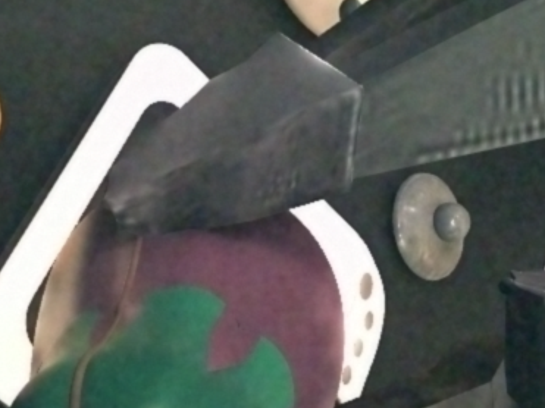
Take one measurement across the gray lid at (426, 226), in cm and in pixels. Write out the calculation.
Physical span ≈ 3.9 cm
Opposite edges: (392, 215), (463, 238)
Span in the image = sqrt((463 - 392)^2 + (238 - 215)^2) = 75 px
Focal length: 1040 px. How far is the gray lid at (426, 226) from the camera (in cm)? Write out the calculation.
Depth = focal length * physical span / span in the image = 1040 * 3.9 / 75 = 54.1 cm
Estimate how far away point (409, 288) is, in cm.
53.9
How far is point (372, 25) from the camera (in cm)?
13.7
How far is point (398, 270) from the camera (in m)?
0.535
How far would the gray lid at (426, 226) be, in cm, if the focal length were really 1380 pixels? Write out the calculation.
Depth = focal length * physical span / span in the image = 1380 * 3.9 / 75 = 71.8 cm
